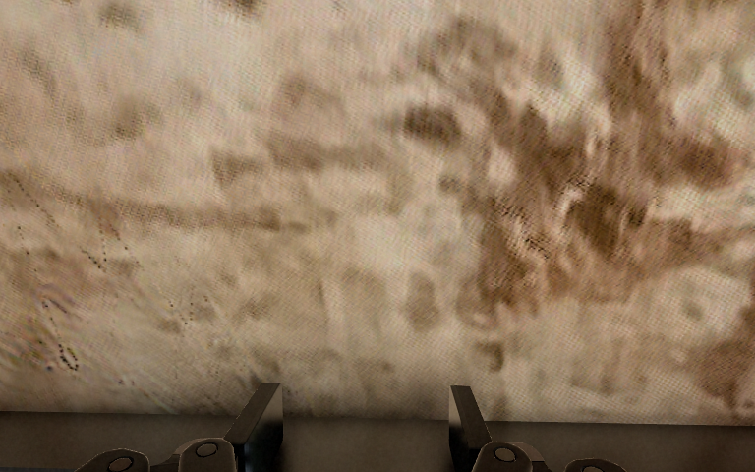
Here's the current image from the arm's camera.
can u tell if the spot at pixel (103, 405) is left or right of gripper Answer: left
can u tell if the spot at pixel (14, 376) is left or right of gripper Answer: left
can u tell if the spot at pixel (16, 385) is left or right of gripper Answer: left
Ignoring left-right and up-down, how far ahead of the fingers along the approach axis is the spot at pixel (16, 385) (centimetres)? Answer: around 0.8 cm
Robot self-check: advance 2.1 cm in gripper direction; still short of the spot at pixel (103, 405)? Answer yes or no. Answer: no
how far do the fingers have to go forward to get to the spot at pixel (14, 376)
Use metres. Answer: around 0.007 m
